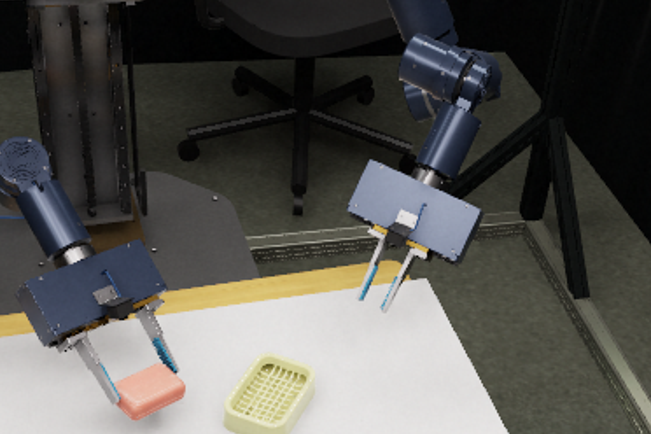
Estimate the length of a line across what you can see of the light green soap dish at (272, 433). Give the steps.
True size ~ 9.3 cm
Edge pixels: (239, 379), (300, 418)
Apparent size = sqrt((300 - 239)**2 + (418 - 379)**2) = 72 px
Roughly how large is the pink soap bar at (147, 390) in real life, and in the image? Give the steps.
True size ~ 7.9 cm
Edge pixels: (117, 406), (177, 376)
Apparent size = sqrt((177 - 117)**2 + (406 - 376)**2) = 67 px
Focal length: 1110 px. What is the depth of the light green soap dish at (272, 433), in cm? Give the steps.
Depth = focal length * true size / apparent size = 1110 * 9.3 / 72 = 143.4 cm
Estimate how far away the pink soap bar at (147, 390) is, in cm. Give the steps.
Depth = focal length * true size / apparent size = 1110 * 7.9 / 67 = 130.9 cm
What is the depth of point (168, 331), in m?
1.54
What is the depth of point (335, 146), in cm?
311.0
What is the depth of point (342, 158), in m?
3.07
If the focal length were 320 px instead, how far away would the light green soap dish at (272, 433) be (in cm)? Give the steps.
Depth = focal length * true size / apparent size = 320 * 9.3 / 72 = 41.3 cm
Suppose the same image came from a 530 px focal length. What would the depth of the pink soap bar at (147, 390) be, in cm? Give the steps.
Depth = focal length * true size / apparent size = 530 * 7.9 / 67 = 62.5 cm
